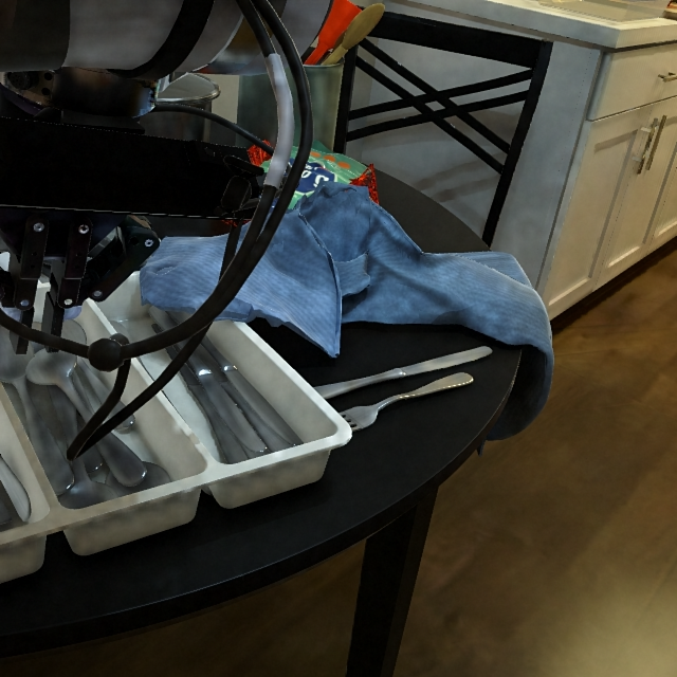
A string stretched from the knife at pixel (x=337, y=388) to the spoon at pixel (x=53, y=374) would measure 0.22 m.
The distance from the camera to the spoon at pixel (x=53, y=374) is 0.58 m.
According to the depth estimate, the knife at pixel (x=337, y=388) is 0.64 m from the camera.
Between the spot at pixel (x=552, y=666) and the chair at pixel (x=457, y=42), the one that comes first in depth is the spot at pixel (x=552, y=666).
